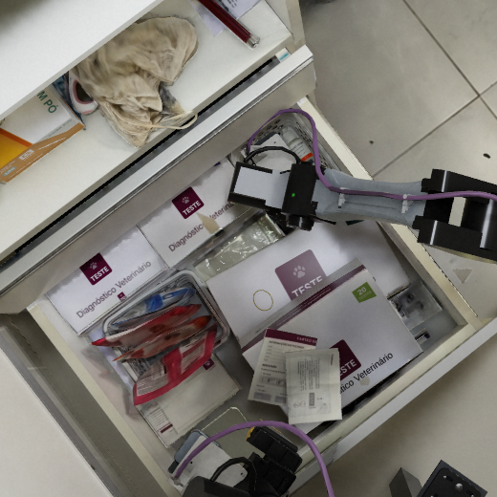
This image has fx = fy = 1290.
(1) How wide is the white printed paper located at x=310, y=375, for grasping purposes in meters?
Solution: 0.08 m.
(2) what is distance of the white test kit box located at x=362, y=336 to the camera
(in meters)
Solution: 1.82 m.
